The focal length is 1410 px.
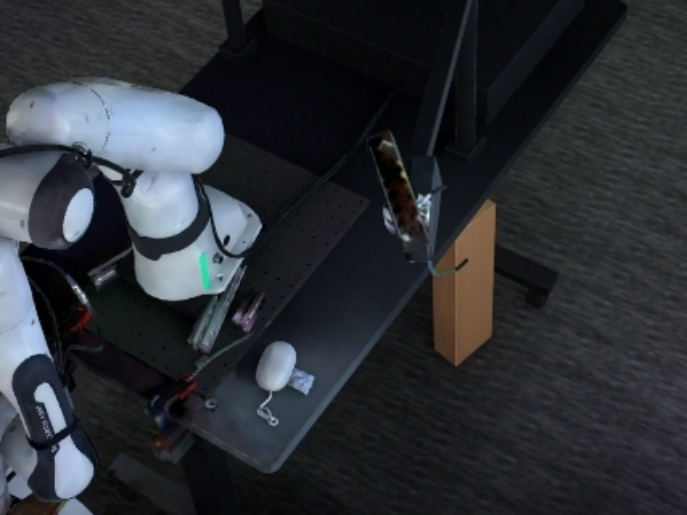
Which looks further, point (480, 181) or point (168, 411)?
point (480, 181)

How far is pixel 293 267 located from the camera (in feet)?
7.515

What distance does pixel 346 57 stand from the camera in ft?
8.378

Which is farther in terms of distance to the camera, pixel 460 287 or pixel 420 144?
pixel 460 287

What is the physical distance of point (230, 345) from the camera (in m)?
2.196

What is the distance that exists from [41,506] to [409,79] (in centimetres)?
100.2

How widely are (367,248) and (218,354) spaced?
31.8 cm

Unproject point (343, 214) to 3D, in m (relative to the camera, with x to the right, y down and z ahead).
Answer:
(0.000, -0.071, 2.350)

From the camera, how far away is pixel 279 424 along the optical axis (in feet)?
6.982

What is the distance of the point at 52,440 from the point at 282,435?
1.357ft

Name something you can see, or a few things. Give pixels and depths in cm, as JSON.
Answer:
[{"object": "white mouse", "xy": [282, 361], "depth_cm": 216.2}]

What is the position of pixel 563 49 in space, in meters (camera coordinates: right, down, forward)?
(0.400, -0.379, 2.564)

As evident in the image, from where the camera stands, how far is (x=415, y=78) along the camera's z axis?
8.131ft

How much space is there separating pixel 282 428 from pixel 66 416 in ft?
1.328

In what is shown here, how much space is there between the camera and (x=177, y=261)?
2.166 meters

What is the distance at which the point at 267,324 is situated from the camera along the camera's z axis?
2.232 meters

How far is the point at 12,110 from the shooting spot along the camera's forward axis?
1731 millimetres

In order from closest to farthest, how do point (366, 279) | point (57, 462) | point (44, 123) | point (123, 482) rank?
point (44, 123)
point (57, 462)
point (366, 279)
point (123, 482)
